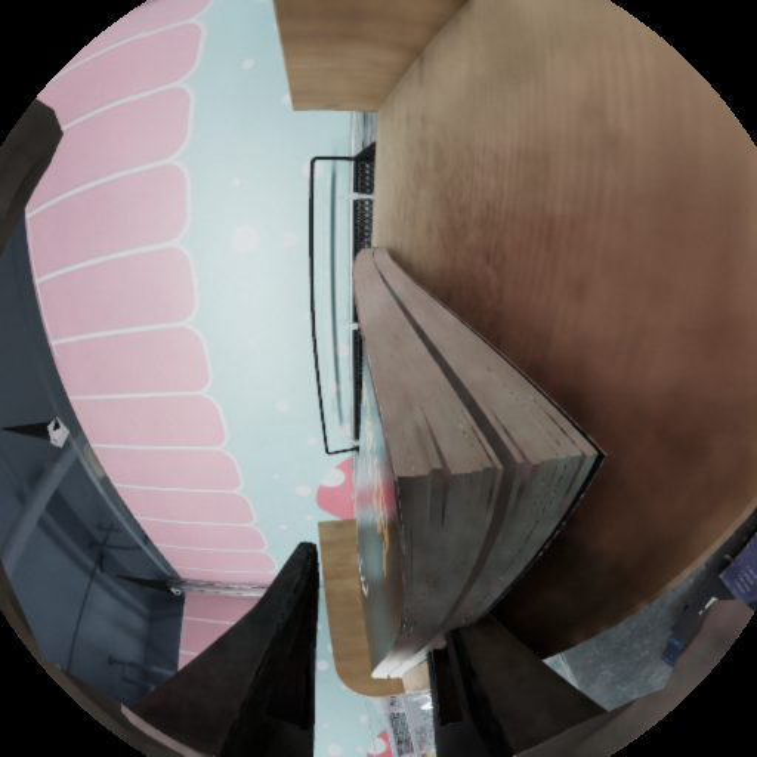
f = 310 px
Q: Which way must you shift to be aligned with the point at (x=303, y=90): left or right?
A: left
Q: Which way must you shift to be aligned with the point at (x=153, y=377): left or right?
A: left
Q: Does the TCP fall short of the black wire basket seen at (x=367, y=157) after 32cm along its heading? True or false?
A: false
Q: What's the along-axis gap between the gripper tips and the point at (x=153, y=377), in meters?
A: 0.281m
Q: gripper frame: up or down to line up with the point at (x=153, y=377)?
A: down
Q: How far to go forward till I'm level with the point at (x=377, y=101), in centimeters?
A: 10.9cm
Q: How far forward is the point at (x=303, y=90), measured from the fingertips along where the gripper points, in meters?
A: 0.091m
